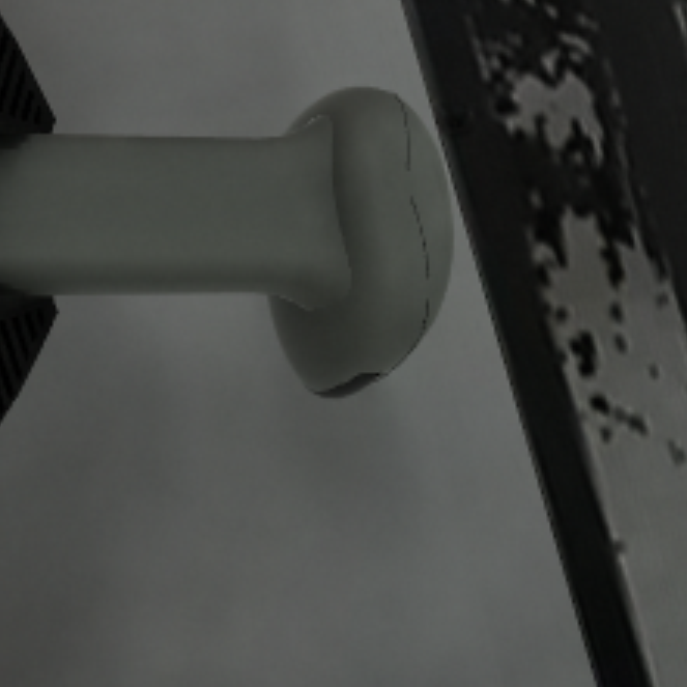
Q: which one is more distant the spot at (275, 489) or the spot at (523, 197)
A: spot at (523, 197)
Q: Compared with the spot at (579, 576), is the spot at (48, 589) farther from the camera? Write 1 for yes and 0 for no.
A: 0
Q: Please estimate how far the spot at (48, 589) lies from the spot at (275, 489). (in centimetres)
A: 7.8
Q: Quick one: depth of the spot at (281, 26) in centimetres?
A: 35.7
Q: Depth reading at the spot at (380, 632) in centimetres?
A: 33.2
